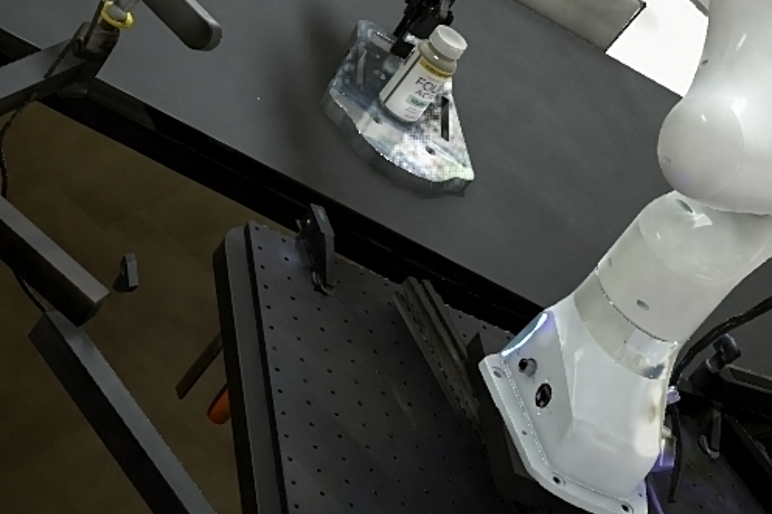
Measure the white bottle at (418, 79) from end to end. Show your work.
Actual span: about 8.9 cm
Opposite edges: (391, 114), (440, 52)
Span in pixels = sqrt((440 - 391)^2 + (114 - 52)^2) = 79 px
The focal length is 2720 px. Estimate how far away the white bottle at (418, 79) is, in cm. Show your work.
Distance from the camera = focal length * actual span / span in pixels = 2720 * 8.9 / 79 = 306.4 cm
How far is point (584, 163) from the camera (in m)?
3.23
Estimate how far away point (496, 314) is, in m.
2.91
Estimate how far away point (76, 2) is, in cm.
278.0
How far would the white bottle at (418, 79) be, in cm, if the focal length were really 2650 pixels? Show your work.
Distance from the camera = focal length * actual span / span in pixels = 2650 * 8.9 / 79 = 298.5 cm
